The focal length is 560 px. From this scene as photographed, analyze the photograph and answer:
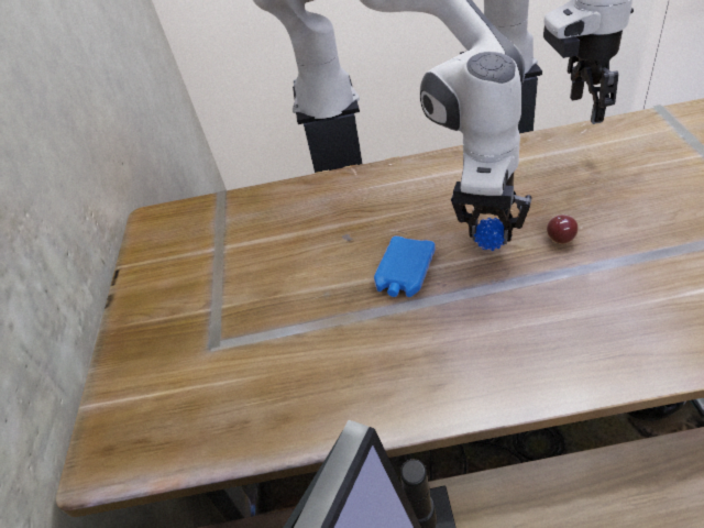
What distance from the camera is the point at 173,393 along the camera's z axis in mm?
939

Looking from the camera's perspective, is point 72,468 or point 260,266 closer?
point 72,468

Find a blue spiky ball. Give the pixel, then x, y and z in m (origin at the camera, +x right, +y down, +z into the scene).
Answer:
(493, 241), at (0.255, -0.041, 1.014)

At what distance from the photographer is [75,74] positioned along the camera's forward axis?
1.193 meters

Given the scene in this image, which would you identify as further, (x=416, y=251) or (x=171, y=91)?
(x=171, y=91)

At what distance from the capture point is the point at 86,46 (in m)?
1.274

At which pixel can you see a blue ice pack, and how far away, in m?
[413,262], 1.042 m

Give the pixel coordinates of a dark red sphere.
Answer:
(559, 228)

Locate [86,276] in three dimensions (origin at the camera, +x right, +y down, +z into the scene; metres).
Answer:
(-0.507, 0.024, 1.074)

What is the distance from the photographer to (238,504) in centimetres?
151.4

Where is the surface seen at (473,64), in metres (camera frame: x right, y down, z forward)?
(0.174, -0.285, 0.803)

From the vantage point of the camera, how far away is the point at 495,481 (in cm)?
89.2

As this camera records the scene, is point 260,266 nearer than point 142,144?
Yes

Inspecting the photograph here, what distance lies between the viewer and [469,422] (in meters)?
0.823

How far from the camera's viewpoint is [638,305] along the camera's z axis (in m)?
0.928

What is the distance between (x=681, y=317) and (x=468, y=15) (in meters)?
0.594

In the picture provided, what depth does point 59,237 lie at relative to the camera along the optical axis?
3.308ft

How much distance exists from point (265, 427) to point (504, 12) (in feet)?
3.743

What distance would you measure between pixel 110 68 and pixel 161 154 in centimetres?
30.3

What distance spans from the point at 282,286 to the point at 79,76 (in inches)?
25.58
